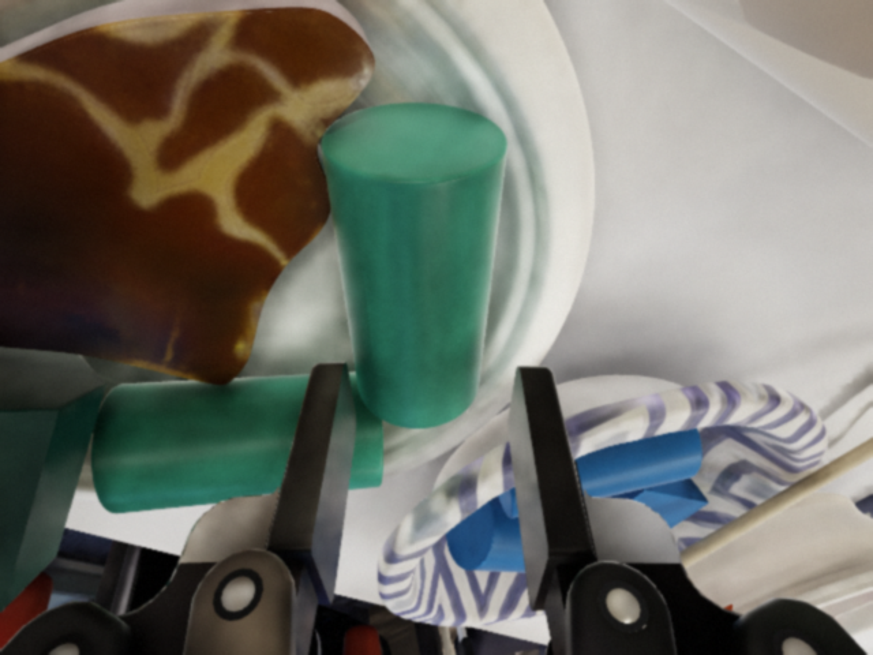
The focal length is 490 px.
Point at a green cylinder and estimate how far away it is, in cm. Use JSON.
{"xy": [418, 178], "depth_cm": 6.8}
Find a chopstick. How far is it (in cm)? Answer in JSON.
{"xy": [770, 509], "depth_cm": 15.6}
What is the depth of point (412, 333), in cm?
8.8
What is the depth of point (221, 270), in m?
0.09
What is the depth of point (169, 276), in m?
0.09
